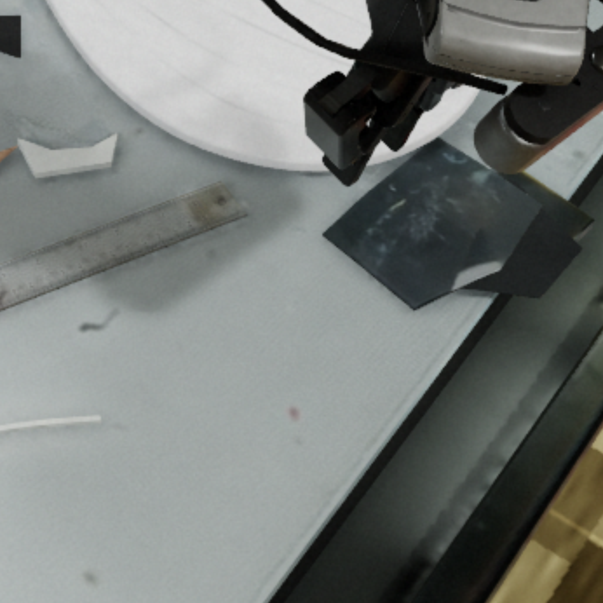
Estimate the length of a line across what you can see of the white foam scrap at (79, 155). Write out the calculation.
True size ≈ 5.3 cm
Edges: (24, 157), (113, 154)
Size in the image = √((113 − 24)² + (157 − 154)²) = 89 px
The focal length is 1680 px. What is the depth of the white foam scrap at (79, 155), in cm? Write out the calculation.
Distance from the camera = focal length × true size ÷ size in the image = 1680 × 5.3 ÷ 89 = 100.0 cm
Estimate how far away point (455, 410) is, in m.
0.978
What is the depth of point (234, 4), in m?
1.094
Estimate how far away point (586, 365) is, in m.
0.966
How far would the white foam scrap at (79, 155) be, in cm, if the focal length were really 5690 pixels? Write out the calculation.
Distance from the camera = focal length × true size ÷ size in the image = 5690 × 5.3 ÷ 89 = 338.8 cm
